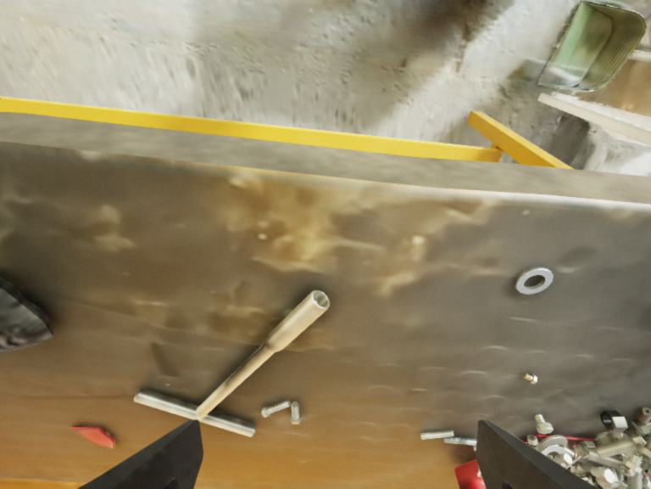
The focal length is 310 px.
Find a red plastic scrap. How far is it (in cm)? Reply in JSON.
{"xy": [105, 439], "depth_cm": 28.0}
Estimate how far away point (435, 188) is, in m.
0.133
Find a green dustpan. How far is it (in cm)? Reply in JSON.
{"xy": [584, 68], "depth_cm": 96.7}
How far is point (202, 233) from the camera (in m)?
0.146
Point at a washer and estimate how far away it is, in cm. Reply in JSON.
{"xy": [543, 272], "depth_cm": 15.3}
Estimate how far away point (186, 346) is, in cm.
20.0
